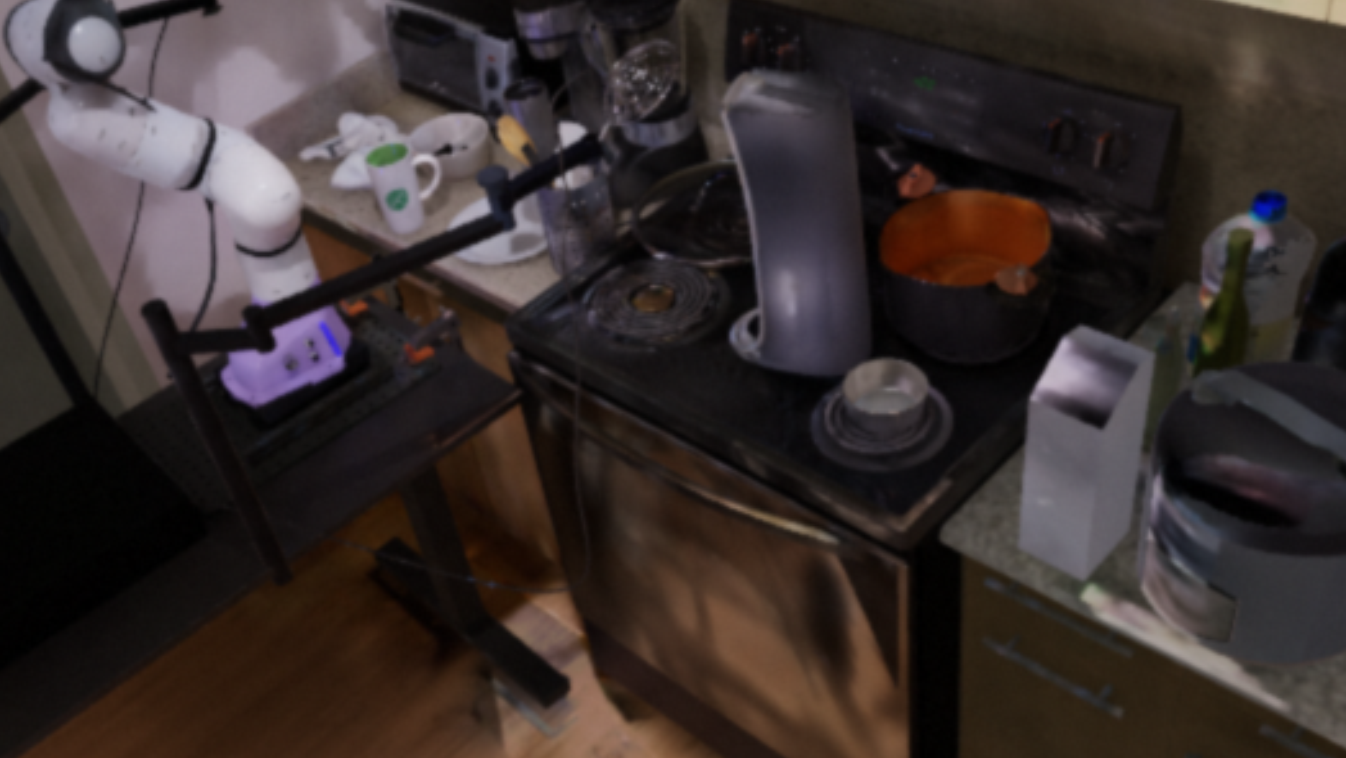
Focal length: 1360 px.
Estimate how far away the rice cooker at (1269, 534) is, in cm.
146.7
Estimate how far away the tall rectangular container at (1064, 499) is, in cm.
167.7
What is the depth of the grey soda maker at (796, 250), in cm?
191.8
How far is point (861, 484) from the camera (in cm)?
174.9
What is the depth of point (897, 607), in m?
1.759
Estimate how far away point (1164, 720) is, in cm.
170.6
